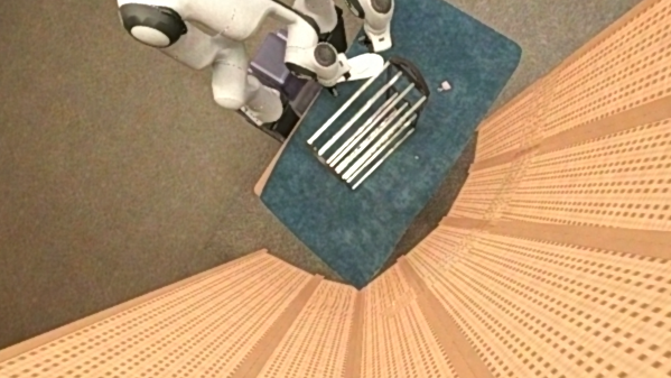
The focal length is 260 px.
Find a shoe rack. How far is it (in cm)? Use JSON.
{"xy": [395, 63], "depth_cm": 84.0}
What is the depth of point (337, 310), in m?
1.479
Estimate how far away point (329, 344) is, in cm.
111.2
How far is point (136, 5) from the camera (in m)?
0.530
